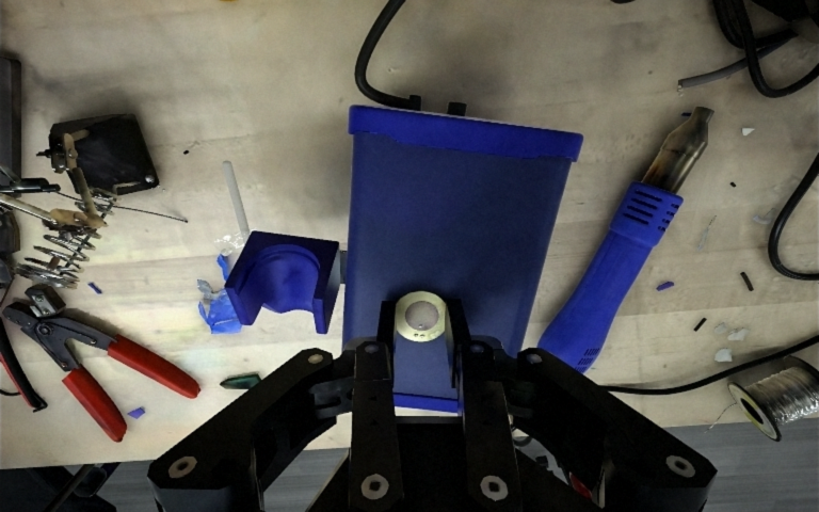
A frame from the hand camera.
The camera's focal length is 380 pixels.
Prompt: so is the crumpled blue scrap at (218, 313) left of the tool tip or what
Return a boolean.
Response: True

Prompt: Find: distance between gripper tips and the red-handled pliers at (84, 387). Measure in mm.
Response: 377mm.

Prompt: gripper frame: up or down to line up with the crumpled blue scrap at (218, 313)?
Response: Down.

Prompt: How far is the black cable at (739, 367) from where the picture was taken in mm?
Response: 345mm.

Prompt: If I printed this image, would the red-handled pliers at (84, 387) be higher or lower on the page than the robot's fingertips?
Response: Lower.

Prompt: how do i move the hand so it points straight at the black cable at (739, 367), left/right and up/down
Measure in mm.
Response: Right: 295mm, down: 124mm.

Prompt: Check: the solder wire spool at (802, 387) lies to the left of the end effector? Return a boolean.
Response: False

